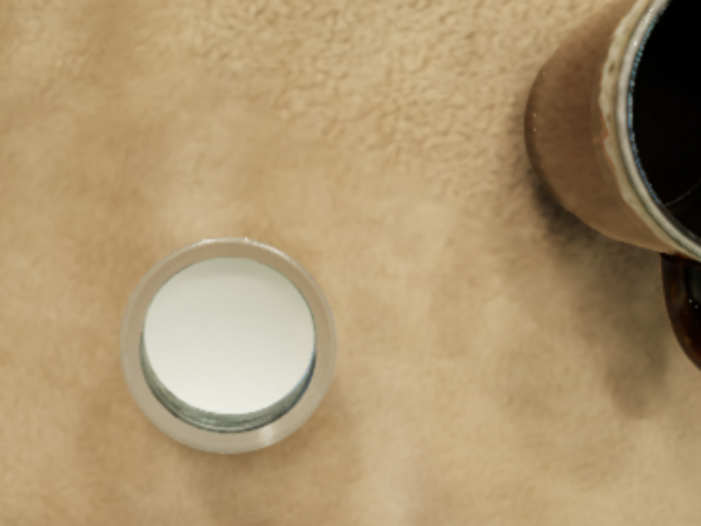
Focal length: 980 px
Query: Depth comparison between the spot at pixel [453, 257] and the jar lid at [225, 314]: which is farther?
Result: The spot at pixel [453, 257] is farther.
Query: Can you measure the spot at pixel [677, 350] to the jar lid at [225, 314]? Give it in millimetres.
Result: My estimate is 150 millimetres.
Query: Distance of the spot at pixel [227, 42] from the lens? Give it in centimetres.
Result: That's 28.3 centimetres.
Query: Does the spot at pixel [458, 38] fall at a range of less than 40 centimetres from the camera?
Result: Yep
